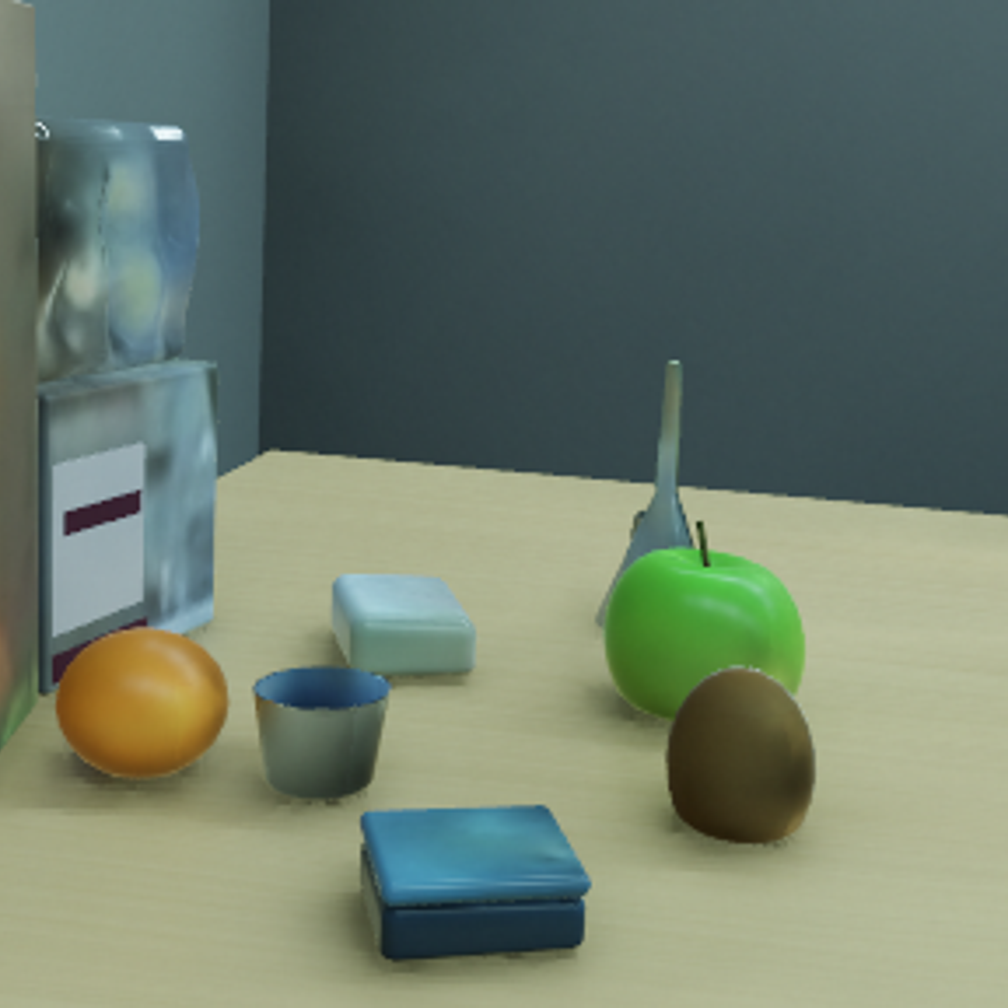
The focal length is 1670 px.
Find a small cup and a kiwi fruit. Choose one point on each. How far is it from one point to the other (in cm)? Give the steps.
Small cup: at (330, 757), depth: about 57.5 cm
Kiwi fruit: at (743, 754), depth: about 56.1 cm
Offset across the image: about 14.1 cm
Depth offset = 57.5 - 56.1 = 1.4 cm
Straight-line distance = sqrt(offset across the image^2 + depth offset^2) = sqrt(14.1^2 + 1.4^2) = 14.2 cm
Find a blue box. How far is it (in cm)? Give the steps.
Position in the image: (547, 922)
Edge pixels: (364, 900), (564, 948)
Apparent size = sqrt((564 - 364)^2 + (948 - 900)^2) = 206 px
Real size: about 6.0 cm
Distance from the camera = focal length * real size / apparent size = 1670 * 6.0 / 206 = 48.6 cm
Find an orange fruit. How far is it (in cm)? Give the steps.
Position in the image: (134, 705)
Edge pixels: (84, 760), (201, 644)
Apparent size = sqrt((201 - 84)^2 + (760 - 644)^2) = 165 px
Real size: about 5.6 cm
Distance from the camera = focal length * real size / apparent size = 1670 * 5.6 / 165 = 56.7 cm
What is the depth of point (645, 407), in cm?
279.0
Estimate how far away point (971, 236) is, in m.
2.673
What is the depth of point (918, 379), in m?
2.728
